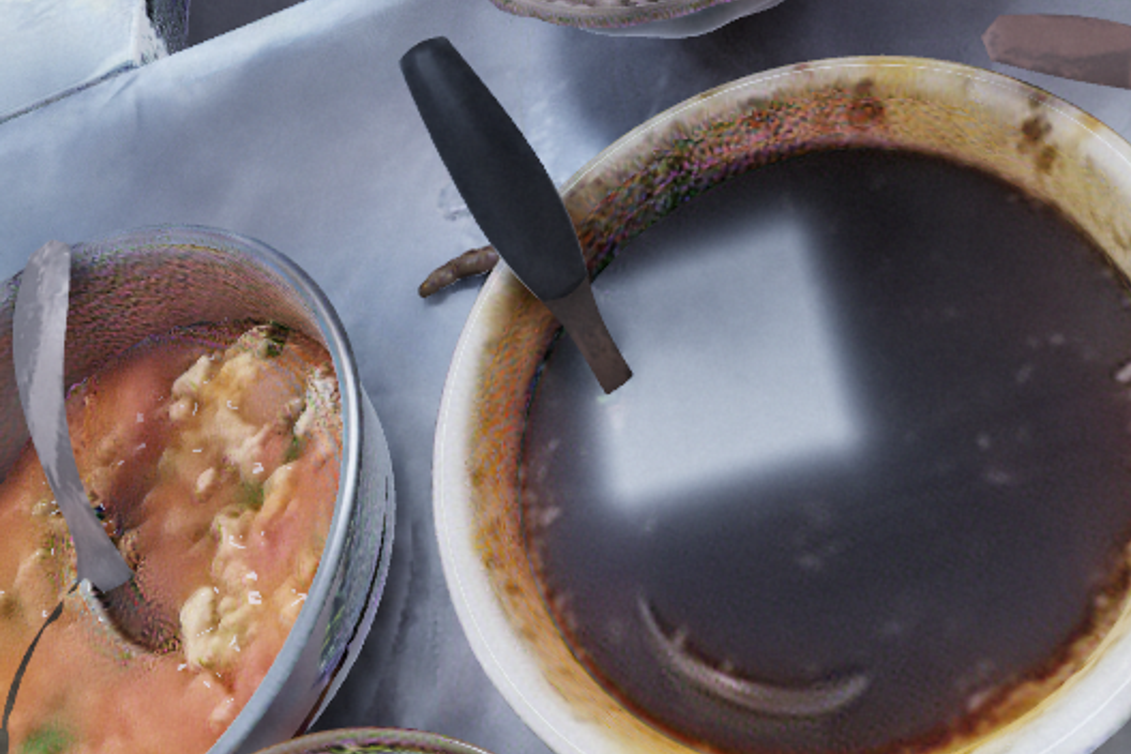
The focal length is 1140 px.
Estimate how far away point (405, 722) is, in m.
0.389
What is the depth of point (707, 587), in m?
0.328
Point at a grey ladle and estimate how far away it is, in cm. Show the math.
Location: (41, 350)
Edge pixels: (30, 253), (97, 586)
Span in pixels = √((97 − 30)² + (586 − 253)²) = 340 px
True span ≈ 13.0 cm
Depth = focal length × true span / span in pixels = 1140 × 13.0 / 340 = 43.6 cm
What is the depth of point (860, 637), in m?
0.309
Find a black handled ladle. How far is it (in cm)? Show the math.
Location: (463, 101)
Edge pixels: (415, 43), (626, 380)
Span in pixels = √((626 − 415)² + (380 − 43)²) = 398 px
True span ≈ 13.0 cm
Depth = focal length × true span / span in pixels = 1140 × 13.0 / 398 = 37.2 cm
